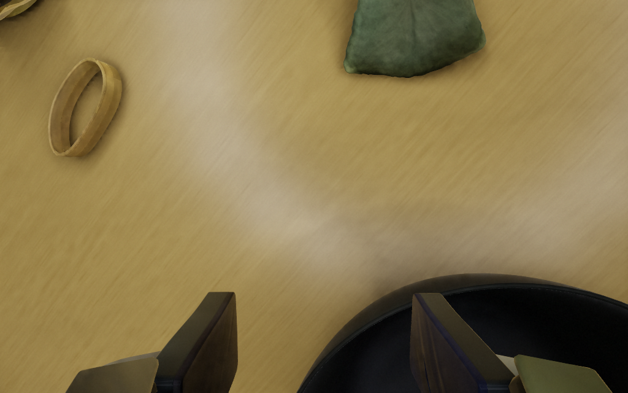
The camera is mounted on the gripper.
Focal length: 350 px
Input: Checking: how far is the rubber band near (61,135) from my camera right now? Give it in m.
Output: 0.193
